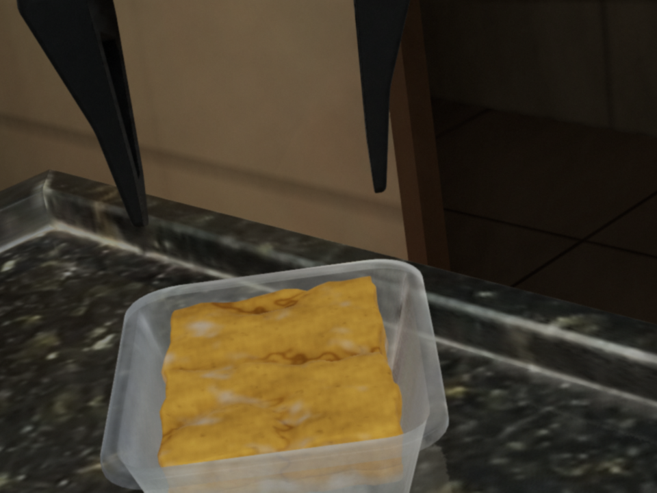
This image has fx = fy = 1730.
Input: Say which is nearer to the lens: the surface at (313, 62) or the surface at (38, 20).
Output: surface at (38, 20)
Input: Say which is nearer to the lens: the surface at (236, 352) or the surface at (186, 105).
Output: surface at (236, 352)
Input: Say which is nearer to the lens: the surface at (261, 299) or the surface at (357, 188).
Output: surface at (261, 299)
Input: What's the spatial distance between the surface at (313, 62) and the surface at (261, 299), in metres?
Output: 1.58
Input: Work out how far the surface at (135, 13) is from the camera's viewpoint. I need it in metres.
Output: 2.36
